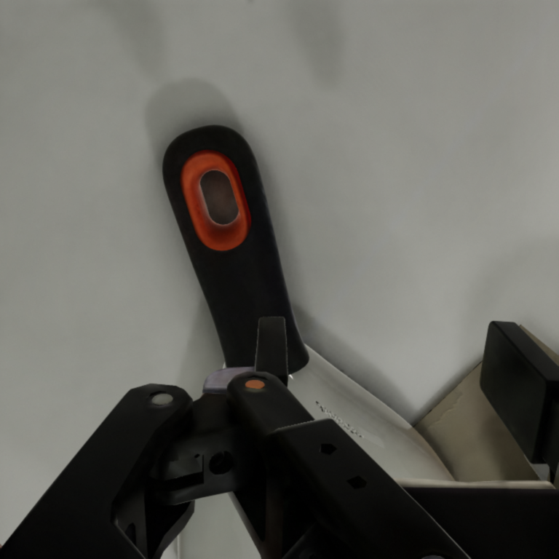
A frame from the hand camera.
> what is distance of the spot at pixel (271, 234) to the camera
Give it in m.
0.227 meters
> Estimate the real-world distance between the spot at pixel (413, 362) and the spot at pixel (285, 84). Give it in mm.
138 millimeters
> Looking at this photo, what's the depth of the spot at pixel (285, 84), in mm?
234 millimeters
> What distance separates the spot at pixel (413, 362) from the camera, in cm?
27.1 centimeters
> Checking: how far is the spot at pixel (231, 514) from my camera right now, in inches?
10.1 inches
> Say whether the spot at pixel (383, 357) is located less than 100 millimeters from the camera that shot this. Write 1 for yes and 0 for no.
0
